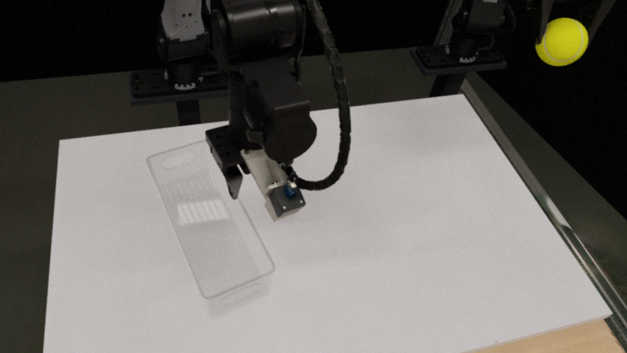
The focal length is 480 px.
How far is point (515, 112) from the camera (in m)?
2.053
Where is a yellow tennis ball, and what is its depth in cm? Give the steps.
Position in the image: (560, 36)
Opposite edges: (545, 32), (583, 53)
Span in the image = √((583 - 545)² + (53 - 32)²) = 43 px
True span ≈ 5.9 cm
Depth = focal length × true span / span in the image = 480 × 5.9 / 43 = 65.9 cm
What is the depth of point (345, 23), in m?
2.079
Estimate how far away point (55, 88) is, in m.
1.867
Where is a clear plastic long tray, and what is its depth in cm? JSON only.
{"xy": [237, 270], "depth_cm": 70.9}
